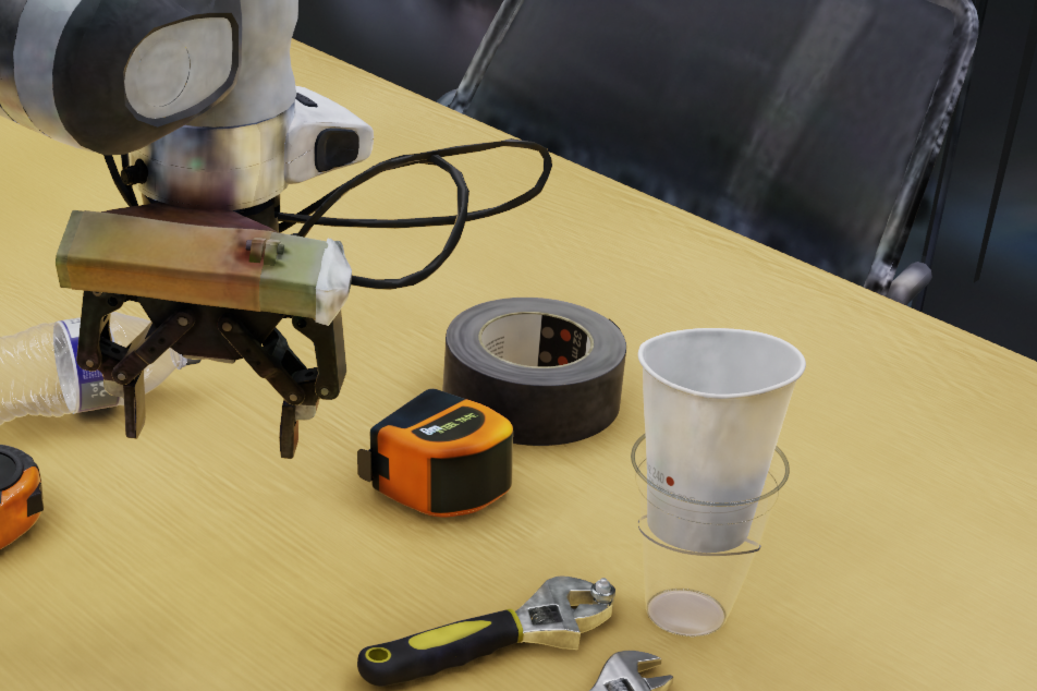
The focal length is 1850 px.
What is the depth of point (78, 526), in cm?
119.5
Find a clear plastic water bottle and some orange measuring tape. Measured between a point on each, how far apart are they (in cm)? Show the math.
Clear plastic water bottle: pixel (49, 378), depth ≈ 126.4 cm
Orange measuring tape: pixel (421, 438), depth ≈ 119.4 cm
Difference across the image ≈ 25.4 cm
Depth difference = 126.4 - 119.4 = 7.0 cm
Straight-line distance = sqrt(difference across the image^2 + depth difference^2) = sqrt(25.4^2 + 7.0^2) = 26.3 cm
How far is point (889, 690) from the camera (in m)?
1.070
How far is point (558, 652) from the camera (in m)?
1.095
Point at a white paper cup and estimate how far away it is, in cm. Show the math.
Pixel: (709, 388)
Edge pixels: (644, 415), (785, 415)
Size in pixels = 785 - 644 = 141 px
Actual size ≈ 7.7 cm
Depth = focal length * actual size / size in pixels = 1850 * 7.7 / 141 = 101.0 cm
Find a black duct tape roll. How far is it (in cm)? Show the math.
Pixel: (489, 346)
Edge pixels: (444, 366), (622, 377)
Size in pixels = sqrt((622 - 444)^2 + (377 - 366)^2) = 178 px
Actual size ≈ 12.4 cm
Depth = focal length * actual size / size in pixels = 1850 * 12.4 / 178 = 128.9 cm
